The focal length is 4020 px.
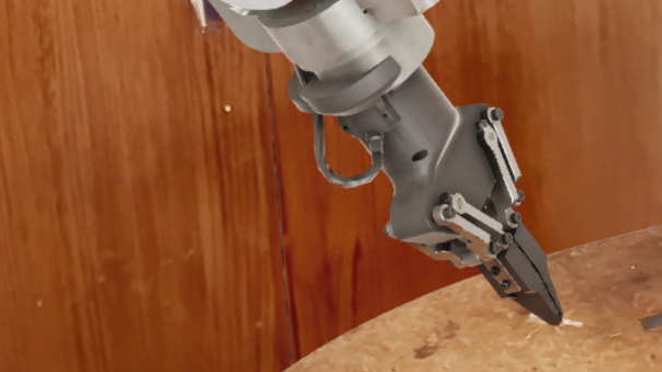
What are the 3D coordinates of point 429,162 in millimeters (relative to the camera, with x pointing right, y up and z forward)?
(51, 12, 2062)

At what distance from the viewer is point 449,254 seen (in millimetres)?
2092

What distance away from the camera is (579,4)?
270.4 cm

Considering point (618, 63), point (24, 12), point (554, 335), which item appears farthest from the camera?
point (618, 63)

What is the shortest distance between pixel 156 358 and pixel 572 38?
1.202 ft

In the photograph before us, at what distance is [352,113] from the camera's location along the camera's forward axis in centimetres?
204.6

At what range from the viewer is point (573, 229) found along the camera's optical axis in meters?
2.836

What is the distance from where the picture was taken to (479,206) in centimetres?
208.9

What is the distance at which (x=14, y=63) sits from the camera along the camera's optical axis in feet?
8.498

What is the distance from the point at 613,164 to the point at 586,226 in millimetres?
56

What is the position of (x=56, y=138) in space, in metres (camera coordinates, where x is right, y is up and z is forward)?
(-0.180, 0.031, 2.641)

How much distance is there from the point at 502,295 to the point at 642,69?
2.186 feet

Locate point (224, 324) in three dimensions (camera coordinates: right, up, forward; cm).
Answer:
(-7.4, -9.6, 279.1)

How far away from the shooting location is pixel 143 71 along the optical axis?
8.616ft

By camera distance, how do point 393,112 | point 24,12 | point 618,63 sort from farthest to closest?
point 618,63 > point 24,12 > point 393,112

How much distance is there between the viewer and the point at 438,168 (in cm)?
206.9

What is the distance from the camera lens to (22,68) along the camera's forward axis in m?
2.595

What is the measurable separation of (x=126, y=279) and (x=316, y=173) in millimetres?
148

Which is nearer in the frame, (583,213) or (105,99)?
(105,99)

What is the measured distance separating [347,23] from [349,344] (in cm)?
24.3

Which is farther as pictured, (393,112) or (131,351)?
(131,351)

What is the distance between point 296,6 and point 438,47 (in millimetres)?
663

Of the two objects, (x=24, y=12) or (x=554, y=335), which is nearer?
(x=554, y=335)
